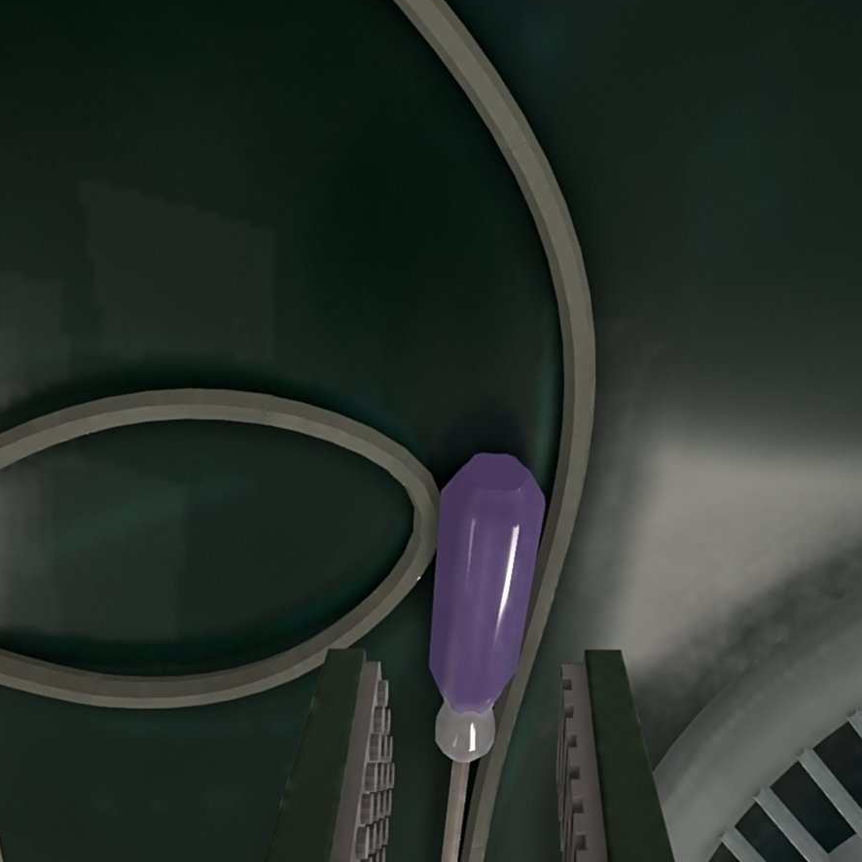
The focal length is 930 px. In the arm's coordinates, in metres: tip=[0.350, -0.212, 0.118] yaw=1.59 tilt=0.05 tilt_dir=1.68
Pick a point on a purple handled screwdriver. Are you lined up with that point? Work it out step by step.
Purple handled screwdriver: pixel (469, 568)
Where the gripper would land: (469, 595)
Error right in the image ≈ 0.000 m
Error up in the image ≈ 0.006 m
Image right, in the arm's axes = (cos(yaw), sin(yaw)) = (cos(1.59), sin(1.59)) = (-0.019, 1.000)
Image up, in the arm's axes = (-sin(yaw), cos(yaw)) = (-1.000, -0.019)
Move = error right * image right + error up * image up = 0.000 * (-0.019, 1.000) + 0.006 * (-1.000, -0.019) = (-0.006, 0.000) m
Goal = tip + move = (0.350, -0.212) + (-0.006, 0.000) = (0.344, -0.212) m
Distance to move = sqrt((-0.006)^2 + 0.000^2) = 0.006 m
Lined up (within 0.02 m)? 0.006 < 0.02, so yes
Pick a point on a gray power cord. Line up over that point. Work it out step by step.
Gray power cord: pixel (423, 3)
Where the gripper would land: (469, 595)
Error right in the image ≈ -0.003 m
Error up in the image ≈ 0.086 m
Image right, in the arm's axes = (cos(yaw), sin(yaw)) = (cos(1.59), sin(1.59)) = (-0.019, 1.000)
Image up, in the arm's axes = (-sin(yaw), cos(yaw)) = (-1.000, -0.019)
Move = error right * image right + error up * image up = -0.003 * (-0.019, 1.000) + 0.086 * (-1.000, -0.019) = (-0.086, -0.005) m
Goal = tip + move = (0.350, -0.212) + (-0.086, -0.005) = (0.264, -0.217) m
Distance to move = sqrt((-0.086)^2 + (-0.005)^2) = 0.086 m
Lined up before the move (within 0.02 m)? 0.086 >= 0.02, so no
